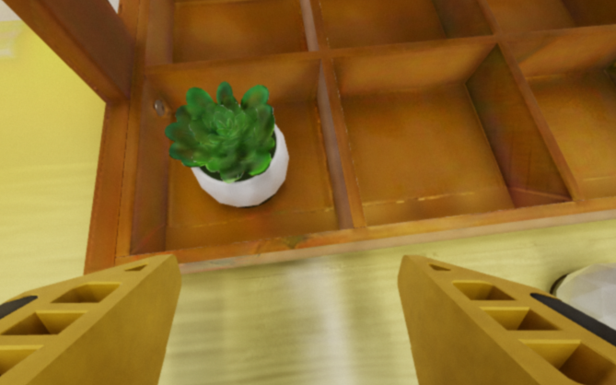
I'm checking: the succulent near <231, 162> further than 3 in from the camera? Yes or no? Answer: yes
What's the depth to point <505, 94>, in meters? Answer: The camera is 0.197 m from point <505, 94>.
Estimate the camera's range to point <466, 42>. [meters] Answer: Approximately 0.197 m.
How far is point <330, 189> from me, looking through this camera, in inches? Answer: About 7.9 in.
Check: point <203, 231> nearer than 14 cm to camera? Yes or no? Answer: no
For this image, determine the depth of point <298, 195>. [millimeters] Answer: Depth: 197 mm.
